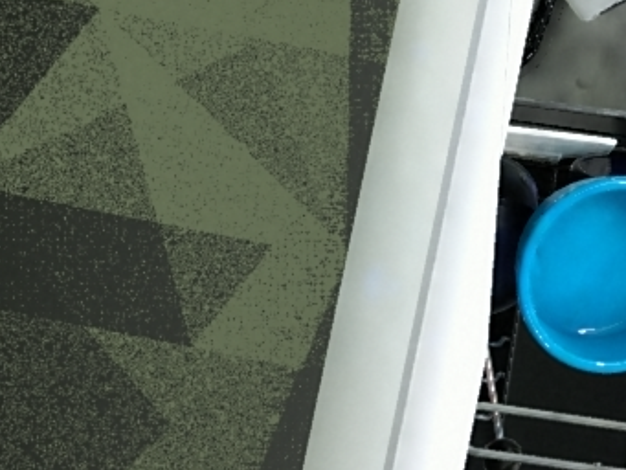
How far do you reckon pixel (432,223) is from the bright blue bowl at (621,241)? Roughly is fine. About 4 ft
Less than 20 ft from the camera: is that where the bright blue bowl at (621,241) is? Answer yes or no. Yes
How far from the camera would you say pixel (160,83) is? Roughly is fine. About 5 ft
Let me know the depth of pixel (474,397). Roughly is fine. About 8 ft
What distance is pixel (571,234) from the camera at? Roughly is fine. About 9 ft
How far into the scene is pixel (481,270), counting from the camera? Roughly is fine. About 7 ft
Pixel (432,223) and pixel (349,426): which one is nearer to the camera? Pixel (349,426)
